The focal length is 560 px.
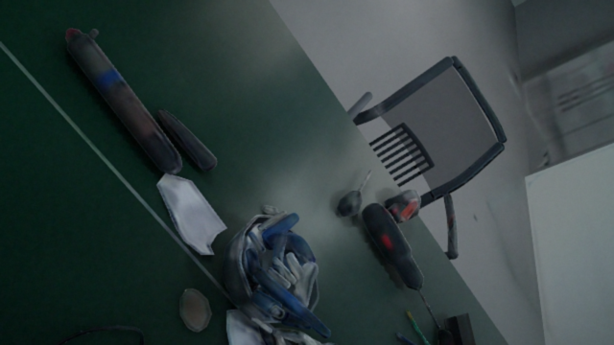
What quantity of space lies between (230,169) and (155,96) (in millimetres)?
146

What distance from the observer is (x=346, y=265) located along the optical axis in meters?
0.939

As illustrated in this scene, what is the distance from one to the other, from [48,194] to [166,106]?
8.93 inches

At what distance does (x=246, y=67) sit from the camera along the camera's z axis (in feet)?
3.050

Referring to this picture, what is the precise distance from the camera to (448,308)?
120.5 cm

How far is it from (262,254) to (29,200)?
0.940 ft

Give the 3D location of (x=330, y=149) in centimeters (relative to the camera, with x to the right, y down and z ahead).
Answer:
(4.5, -4.3, 105.5)

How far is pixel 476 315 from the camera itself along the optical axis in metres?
1.316

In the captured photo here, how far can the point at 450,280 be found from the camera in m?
1.274

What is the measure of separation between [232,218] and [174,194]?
0.103 m

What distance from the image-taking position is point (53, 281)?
1.694 feet

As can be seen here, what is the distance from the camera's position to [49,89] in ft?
1.957

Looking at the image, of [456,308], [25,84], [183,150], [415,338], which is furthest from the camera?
[456,308]

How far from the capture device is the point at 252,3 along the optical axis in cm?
103.6

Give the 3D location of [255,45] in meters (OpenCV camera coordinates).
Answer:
(-0.091, -0.225, 0.984)

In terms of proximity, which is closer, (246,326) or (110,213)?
(110,213)

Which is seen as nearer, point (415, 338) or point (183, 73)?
point (183, 73)
